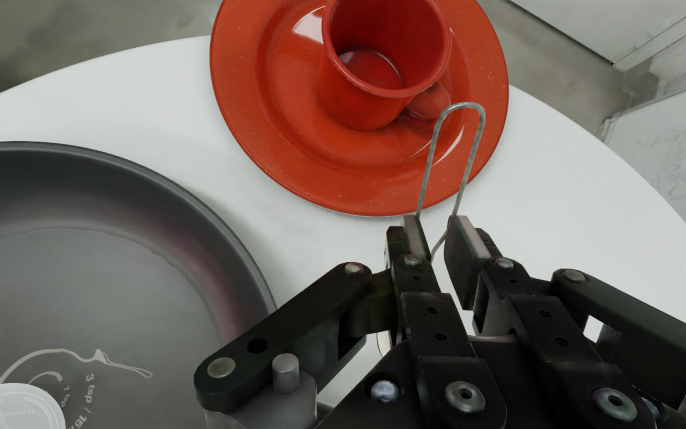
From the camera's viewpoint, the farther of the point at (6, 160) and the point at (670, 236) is the point at (670, 236).
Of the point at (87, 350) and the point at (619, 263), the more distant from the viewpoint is the point at (619, 263).
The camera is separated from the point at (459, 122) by 35 centimeters.
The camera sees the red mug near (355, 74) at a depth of 35 centimeters.
